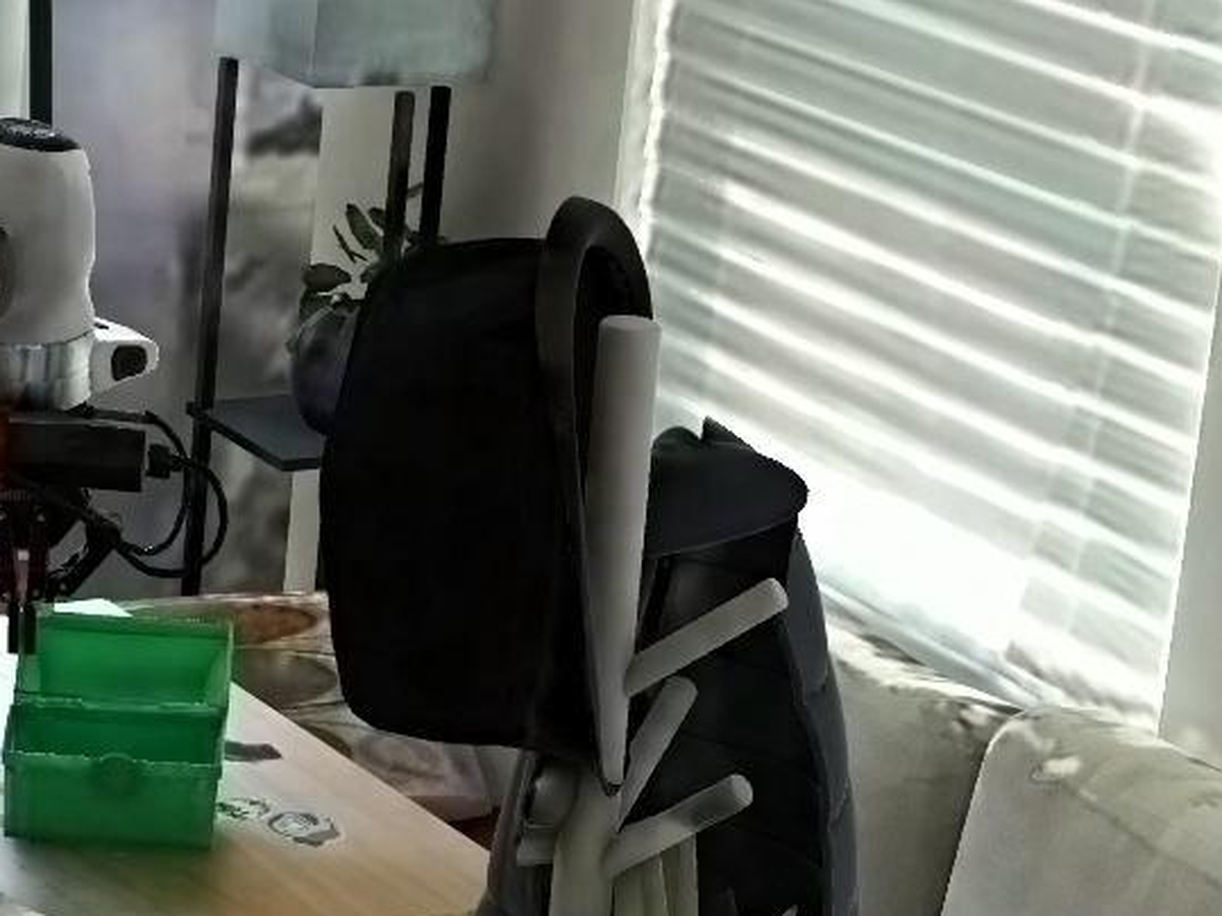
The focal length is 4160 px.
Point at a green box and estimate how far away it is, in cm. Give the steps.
Location: (71, 728)
Opposite edges: (6, 721), (224, 737)
Span in pixels = √((224 - 6)² + (737 - 721)²) = 219 px
True span ≈ 13.8 cm
Depth = focal length × true span / span in pixels = 4160 × 13.8 / 219 = 262.1 cm
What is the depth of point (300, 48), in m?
4.36
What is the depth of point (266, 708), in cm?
290.9
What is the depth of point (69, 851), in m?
2.62
